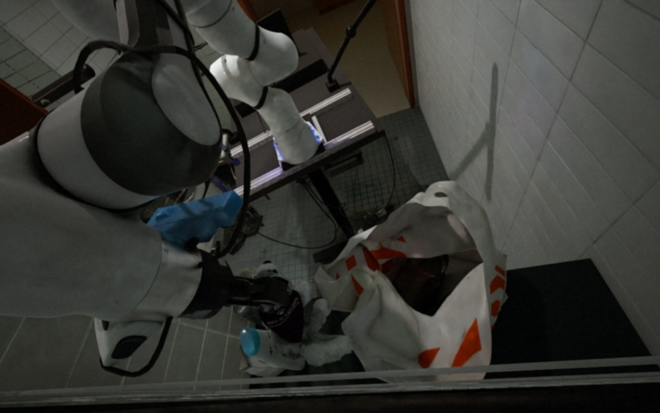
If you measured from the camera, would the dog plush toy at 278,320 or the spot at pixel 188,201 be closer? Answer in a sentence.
Between the spot at pixel 188,201 and the dog plush toy at 278,320, the nearer to the camera turns out to be the dog plush toy at 278,320.
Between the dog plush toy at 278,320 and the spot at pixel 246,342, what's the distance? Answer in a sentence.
In the real scene, the dog plush toy at 278,320 and the spot at pixel 246,342 are separated by 4.8 in, point to point.
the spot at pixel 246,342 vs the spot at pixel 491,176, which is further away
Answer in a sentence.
From the camera's viewpoint, the farther of the spot at pixel 246,342 and the spot at pixel 491,176 is the spot at pixel 491,176.
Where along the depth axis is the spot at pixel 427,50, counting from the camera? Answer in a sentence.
From where the picture was taken, the spot at pixel 427,50 is about 60.1 in away.
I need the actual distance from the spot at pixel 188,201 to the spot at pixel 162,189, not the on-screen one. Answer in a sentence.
The spot at pixel 188,201 and the spot at pixel 162,189 are 83.5 in apart.
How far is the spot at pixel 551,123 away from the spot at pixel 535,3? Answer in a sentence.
From the spot at pixel 551,123 to the spot at pixel 535,3 it is 9.4 in.
